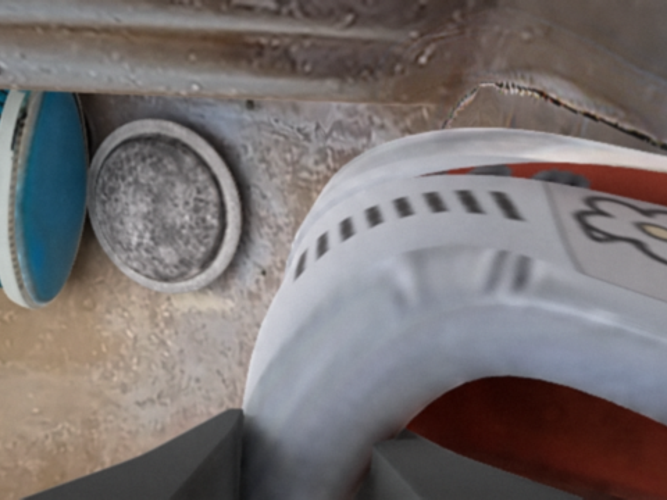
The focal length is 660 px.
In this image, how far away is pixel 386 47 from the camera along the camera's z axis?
0.215m

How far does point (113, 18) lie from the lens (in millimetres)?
205

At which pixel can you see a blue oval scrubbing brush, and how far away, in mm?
(13, 213), 320 mm

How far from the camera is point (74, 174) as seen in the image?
35.0 cm

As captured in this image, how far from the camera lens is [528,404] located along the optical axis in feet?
0.370

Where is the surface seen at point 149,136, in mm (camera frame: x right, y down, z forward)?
(-97, -60, 342)

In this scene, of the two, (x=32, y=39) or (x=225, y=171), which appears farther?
(x=225, y=171)

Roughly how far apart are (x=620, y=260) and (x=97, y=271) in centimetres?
36.5

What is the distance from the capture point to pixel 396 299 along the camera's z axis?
0.073 m

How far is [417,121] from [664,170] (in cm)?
16.6

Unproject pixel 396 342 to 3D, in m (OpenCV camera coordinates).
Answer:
(0.006, 0.009, 0.068)

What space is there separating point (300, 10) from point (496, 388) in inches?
5.33

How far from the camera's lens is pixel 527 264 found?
72 millimetres

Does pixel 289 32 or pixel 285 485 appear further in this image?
pixel 289 32

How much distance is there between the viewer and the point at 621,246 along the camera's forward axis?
0.074m

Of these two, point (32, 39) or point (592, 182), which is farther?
point (32, 39)

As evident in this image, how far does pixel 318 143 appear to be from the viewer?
1.020 ft

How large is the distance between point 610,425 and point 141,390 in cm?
32.1
